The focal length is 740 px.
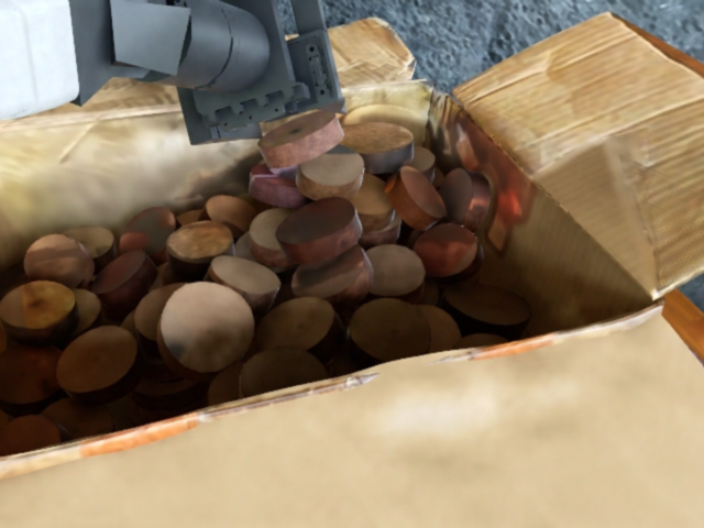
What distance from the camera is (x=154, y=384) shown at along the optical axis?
1.778 feet

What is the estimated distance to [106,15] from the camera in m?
0.340

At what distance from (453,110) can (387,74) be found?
0.084 metres

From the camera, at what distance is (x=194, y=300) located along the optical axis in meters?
0.494

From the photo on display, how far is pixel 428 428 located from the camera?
38.3cm

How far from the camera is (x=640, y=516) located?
0.373 meters

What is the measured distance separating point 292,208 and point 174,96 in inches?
5.39

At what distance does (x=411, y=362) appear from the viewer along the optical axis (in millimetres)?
397

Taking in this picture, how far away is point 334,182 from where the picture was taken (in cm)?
58.9

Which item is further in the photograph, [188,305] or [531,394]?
[188,305]

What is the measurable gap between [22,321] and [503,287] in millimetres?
378

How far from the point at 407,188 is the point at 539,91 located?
0.139 m

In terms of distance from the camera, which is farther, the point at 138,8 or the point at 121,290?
the point at 121,290

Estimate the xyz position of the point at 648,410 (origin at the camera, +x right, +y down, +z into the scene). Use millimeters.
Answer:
(162, 80, 407)

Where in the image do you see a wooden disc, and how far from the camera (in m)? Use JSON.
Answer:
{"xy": [328, 130], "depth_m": 0.584}

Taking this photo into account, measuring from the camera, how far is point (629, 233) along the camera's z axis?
48.1 centimetres

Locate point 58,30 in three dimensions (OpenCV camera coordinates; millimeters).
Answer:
(-126, -101, 315)

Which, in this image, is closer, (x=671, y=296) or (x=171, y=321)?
(x=171, y=321)
